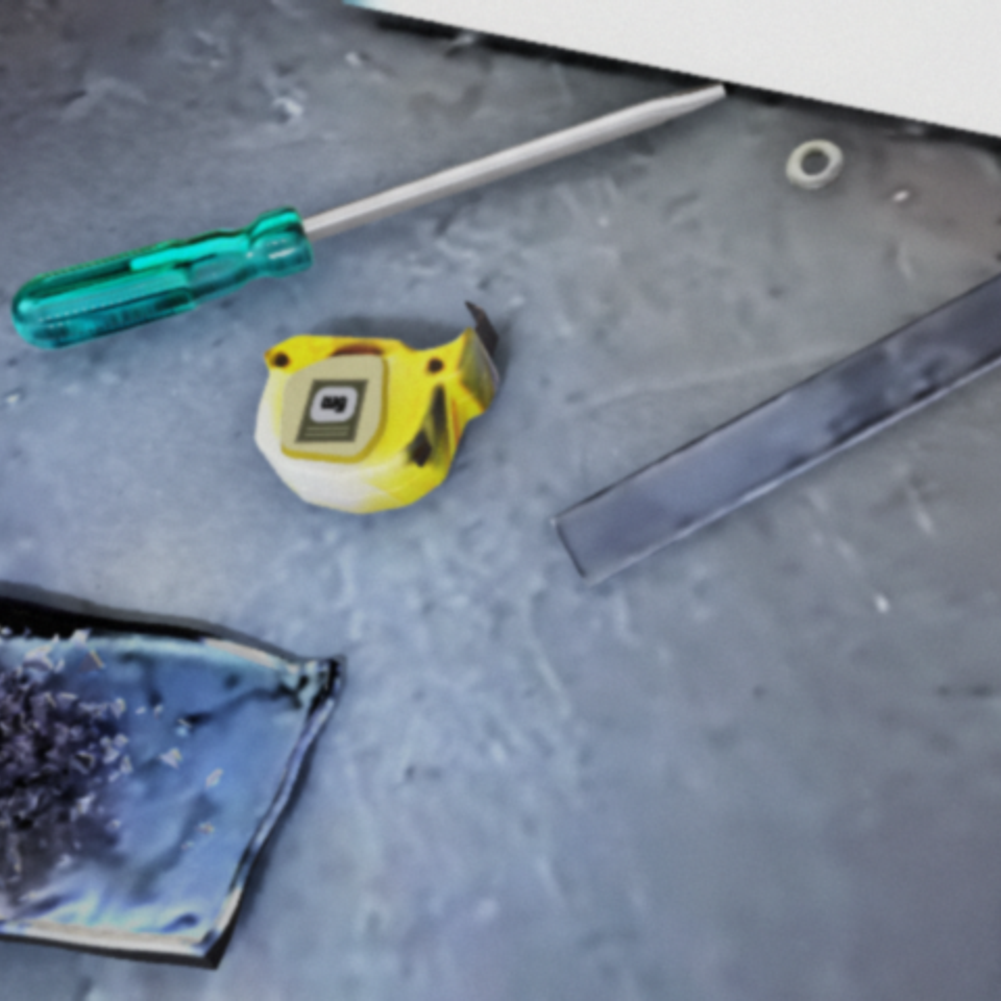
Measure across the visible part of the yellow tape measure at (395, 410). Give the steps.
True span ≈ 7.1 cm
Edges: (256, 440), (496, 390)
Span in pixels = √((496 − 256)² + (440 − 390)²) = 245 px
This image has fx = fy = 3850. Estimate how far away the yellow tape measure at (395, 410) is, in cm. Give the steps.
Distance from the camera = focal length × true span / span in pixels = 3850 × 7.1 / 245 = 111.6 cm
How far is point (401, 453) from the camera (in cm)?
109.8
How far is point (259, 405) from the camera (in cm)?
112.1
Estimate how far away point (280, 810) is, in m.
1.067
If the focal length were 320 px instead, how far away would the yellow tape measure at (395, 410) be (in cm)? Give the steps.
Distance from the camera = focal length × true span / span in pixels = 320 × 7.1 / 245 = 9.3 cm
